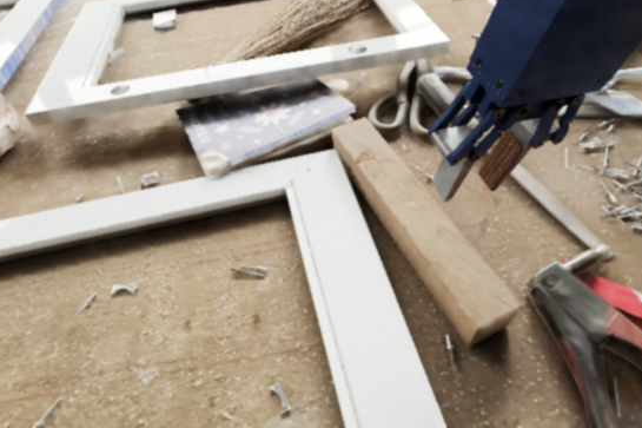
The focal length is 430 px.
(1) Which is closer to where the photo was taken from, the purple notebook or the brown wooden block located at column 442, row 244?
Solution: The brown wooden block
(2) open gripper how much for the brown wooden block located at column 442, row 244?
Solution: 2.4 in
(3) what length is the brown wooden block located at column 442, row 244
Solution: 11.0 in
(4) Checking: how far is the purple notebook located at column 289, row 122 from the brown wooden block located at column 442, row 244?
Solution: 10.2 in
